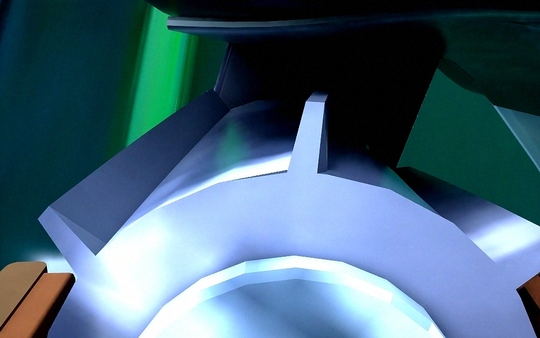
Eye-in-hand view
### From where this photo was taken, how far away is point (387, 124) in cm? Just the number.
12.1

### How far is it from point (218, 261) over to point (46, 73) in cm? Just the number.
70.2

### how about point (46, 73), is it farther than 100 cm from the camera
No

